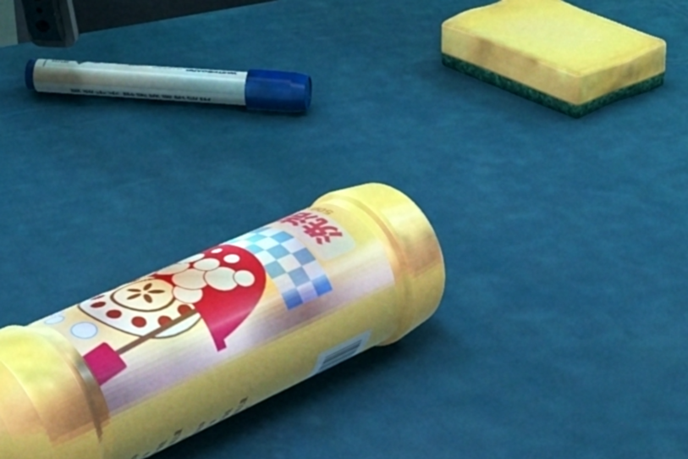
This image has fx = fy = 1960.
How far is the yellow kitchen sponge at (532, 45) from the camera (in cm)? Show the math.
Real size ≈ 10.5 cm
Edge pixels: (455, 16), (648, 90)
Size in the image = √((648 − 455)² + (90 − 16)²) = 207 px
Distance from the camera = focal length × real size ÷ size in the image = 1960 × 10.5 ÷ 207 = 99.4 cm
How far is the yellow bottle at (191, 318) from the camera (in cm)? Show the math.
Real size ≈ 5.6 cm
Edge pixels: (166, 266), (237, 412)
Size in the image = √((237 − 166)² + (412 − 266)²) = 162 px
Distance from the camera = focal length × real size ÷ size in the image = 1960 × 5.6 ÷ 162 = 67.8 cm
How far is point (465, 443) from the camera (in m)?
0.691
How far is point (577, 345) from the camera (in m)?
0.750
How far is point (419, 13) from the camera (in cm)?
104.9
